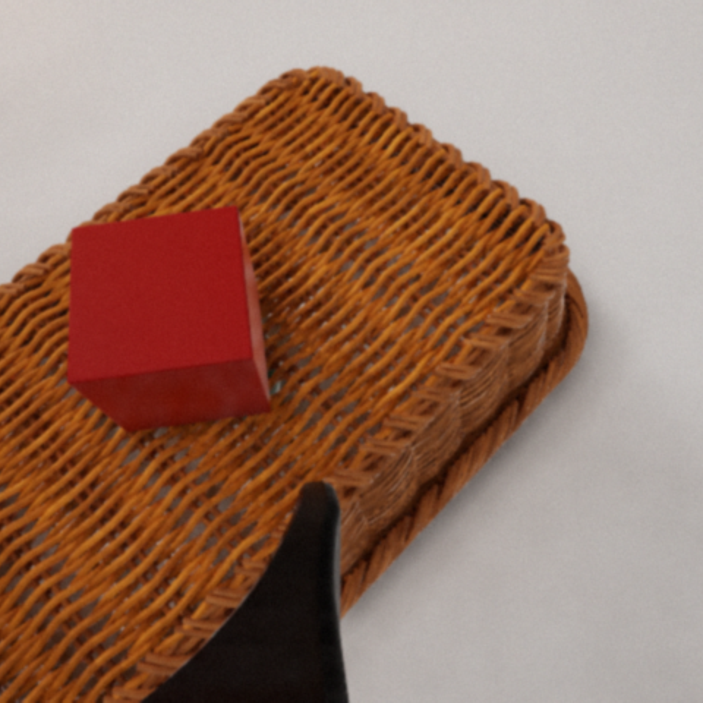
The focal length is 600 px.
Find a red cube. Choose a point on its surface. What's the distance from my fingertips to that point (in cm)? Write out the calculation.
Where the fingertips would meet: pixel (548, 514), depth ≈ 11.5 cm
Red cube: pixel (145, 281), depth ≈ 16.0 cm
Forward = object depth - fingertip depth = 16.0 - 11.5 = 4.5 cm
Right of the fingertips ≈ -8.9 cm
Down from the fingertips ≈ -5.0 cm
Straight-line distance = sqrt(forward^2 + right^2 + down^2) = sqrt(4.5^2 + (-8.9)^2 + (-5.0)^2) = 11.2 cm
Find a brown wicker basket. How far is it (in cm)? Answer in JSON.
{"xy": [378, 506], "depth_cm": 20.7}
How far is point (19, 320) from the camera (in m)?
0.213
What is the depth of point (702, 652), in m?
0.217
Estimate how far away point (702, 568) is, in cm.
22.8
